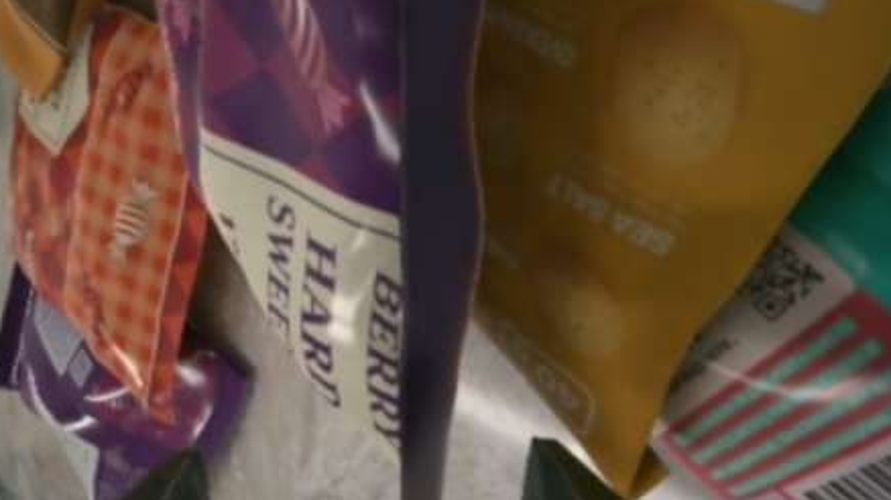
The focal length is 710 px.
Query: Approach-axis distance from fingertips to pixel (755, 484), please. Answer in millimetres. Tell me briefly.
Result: The approach-axis offset between the TCP and pixel (755, 484) is 14 mm.
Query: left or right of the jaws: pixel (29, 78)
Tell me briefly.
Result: With the gripper as reference, pixel (29, 78) sits to the left.
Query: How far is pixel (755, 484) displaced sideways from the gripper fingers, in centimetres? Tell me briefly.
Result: For the fingers to line up with pixel (755, 484), the hand should shift 6.5 cm right.
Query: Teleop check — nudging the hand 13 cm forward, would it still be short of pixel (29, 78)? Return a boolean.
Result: true
